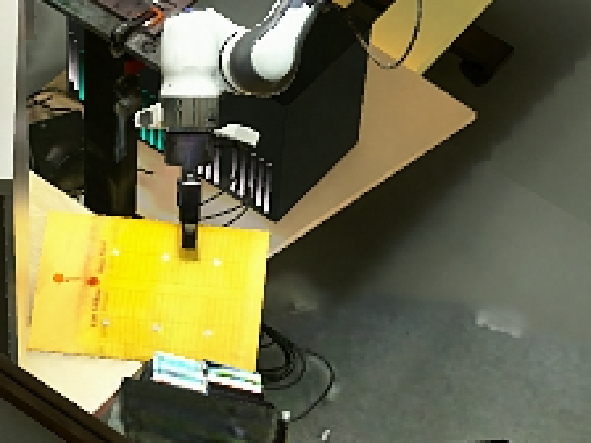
Query: Relative to the camera, is the surface at (542, 177) farther off than the surface at (122, 412)?
Result: yes
Query: Relative to the camera, is the surface at (172, 238) farther off than the surface at (404, 296)?
Result: no
Query: Between the surface at (542, 177) and the surface at (447, 56), what's the distance?
Result: 1.2 feet
Query: distance camera the surface at (394, 254)
Result: 18.1 feet
Query: Give the depth of the surface at (447, 56) relative to the camera.
Result: 19.1 feet
